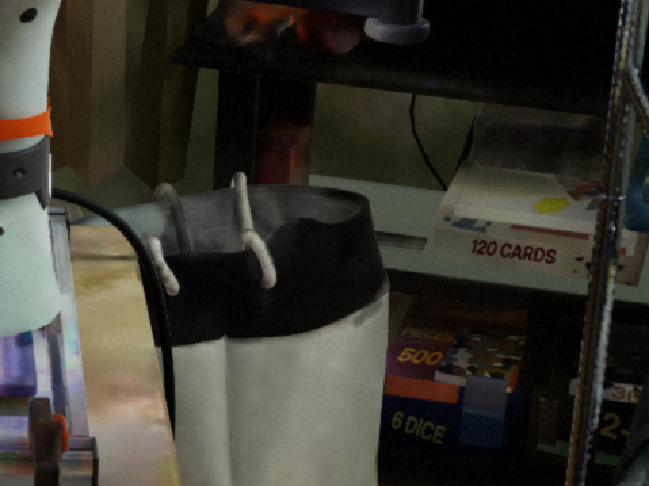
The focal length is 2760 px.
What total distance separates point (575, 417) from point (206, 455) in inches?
31.17

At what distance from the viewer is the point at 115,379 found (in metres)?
2.117

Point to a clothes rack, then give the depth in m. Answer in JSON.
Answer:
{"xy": [592, 371], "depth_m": 2.593}

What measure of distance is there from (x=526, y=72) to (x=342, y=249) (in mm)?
402

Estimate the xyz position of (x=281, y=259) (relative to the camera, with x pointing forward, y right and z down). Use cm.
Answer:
(333.2, -5.2, 2.0)

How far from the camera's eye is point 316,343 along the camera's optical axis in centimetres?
333.7

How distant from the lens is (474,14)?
373.8 centimetres

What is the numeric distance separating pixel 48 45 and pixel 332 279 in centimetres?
135.5

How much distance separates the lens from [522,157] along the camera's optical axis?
372.4cm

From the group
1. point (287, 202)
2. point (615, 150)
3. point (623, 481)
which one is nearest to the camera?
point (623, 481)

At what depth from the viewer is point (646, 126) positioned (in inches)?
92.10

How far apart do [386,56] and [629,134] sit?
1133 mm

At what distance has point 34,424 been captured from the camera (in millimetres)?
1877

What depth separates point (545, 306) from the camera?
11.867 ft

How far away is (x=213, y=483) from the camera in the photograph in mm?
3321

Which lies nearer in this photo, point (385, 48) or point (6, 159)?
point (6, 159)

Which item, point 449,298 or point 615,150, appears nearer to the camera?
point 615,150

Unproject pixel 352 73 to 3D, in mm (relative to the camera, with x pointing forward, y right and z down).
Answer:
(3534, 36, -217)
